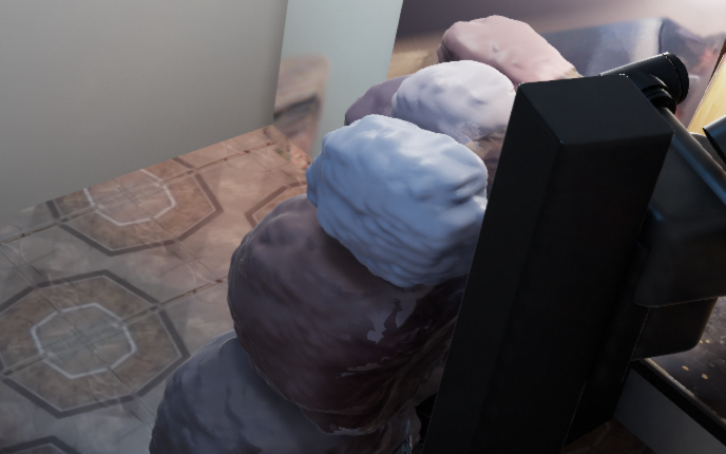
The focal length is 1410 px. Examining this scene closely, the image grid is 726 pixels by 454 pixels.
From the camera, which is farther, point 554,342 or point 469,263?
point 469,263

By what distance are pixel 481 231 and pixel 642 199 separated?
25.3cm

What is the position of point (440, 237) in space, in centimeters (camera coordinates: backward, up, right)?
(-242.2, -1.7, 13.3)

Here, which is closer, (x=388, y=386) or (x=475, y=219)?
(x=475, y=219)

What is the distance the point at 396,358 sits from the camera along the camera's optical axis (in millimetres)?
2607

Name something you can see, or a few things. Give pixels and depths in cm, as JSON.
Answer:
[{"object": "lumpy bag", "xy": [431, 226], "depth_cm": 242.5}]

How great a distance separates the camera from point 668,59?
2256 millimetres

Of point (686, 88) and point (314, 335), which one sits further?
point (314, 335)

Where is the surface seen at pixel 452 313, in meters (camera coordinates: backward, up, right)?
(-2.638, -0.161, 0.167)

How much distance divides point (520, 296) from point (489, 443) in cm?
32.0

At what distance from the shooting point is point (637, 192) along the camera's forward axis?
6.452 ft

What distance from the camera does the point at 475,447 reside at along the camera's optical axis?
87.75 inches

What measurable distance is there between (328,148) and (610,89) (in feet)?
2.305

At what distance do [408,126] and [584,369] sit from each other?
62.7cm

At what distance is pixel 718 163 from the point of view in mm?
2137

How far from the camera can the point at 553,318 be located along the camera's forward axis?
2.081m

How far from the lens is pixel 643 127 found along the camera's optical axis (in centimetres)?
191.6

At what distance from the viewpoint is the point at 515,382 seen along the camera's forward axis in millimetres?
2150
